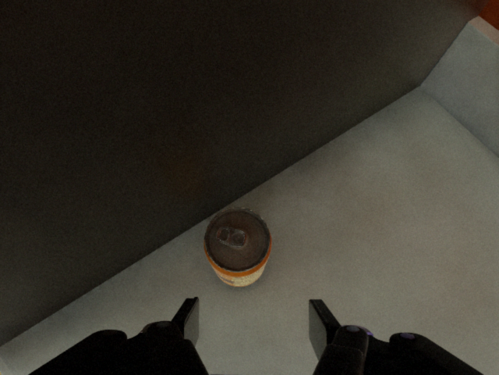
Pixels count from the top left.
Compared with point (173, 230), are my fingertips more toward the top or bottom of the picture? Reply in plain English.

The fingertips are closer to the bottom edge than point (173, 230).

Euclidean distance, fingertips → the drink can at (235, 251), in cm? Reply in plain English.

Straight-line range from the fingertips to the drink can at (235, 251): 8.4 centimetres.

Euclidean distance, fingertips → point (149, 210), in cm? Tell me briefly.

Straight-line range from the fingertips to point (149, 210): 13.8 centimetres.

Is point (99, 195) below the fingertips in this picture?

No.

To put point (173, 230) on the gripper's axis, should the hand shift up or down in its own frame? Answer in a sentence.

In the gripper's own frame, the vertical direction toward point (173, 230) is up.

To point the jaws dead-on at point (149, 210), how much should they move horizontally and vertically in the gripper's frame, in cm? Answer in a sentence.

Aligning the claw with point (149, 210) in the gripper frame takes 8.7 centimetres left and 4.9 centimetres up.

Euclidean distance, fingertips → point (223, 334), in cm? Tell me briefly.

Straight-line range from the fingertips to point (223, 334): 17.3 centimetres.

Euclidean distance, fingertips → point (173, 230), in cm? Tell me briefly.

Straight-line range from the fingertips to point (173, 230): 18.6 centimetres.

